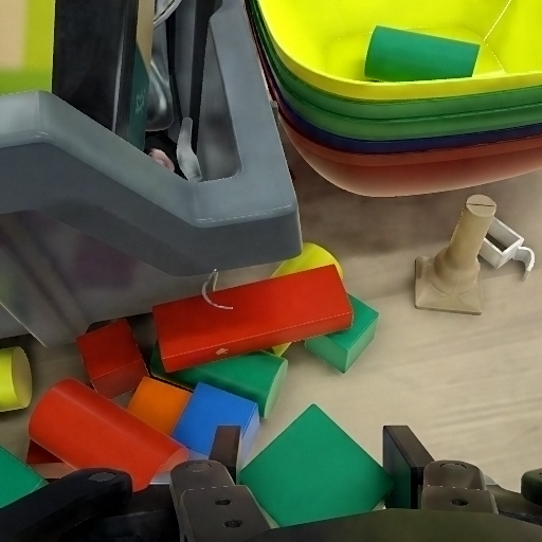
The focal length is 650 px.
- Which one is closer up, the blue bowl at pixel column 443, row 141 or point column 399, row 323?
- The blue bowl at pixel column 443, row 141
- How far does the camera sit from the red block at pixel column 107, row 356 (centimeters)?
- 30.5cm
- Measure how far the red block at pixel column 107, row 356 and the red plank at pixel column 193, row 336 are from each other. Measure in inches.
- 1.8in
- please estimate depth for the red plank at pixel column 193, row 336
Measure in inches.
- 11.4in
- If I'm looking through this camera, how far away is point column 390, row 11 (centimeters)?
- 41.5cm
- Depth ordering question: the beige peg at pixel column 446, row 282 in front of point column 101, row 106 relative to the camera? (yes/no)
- No
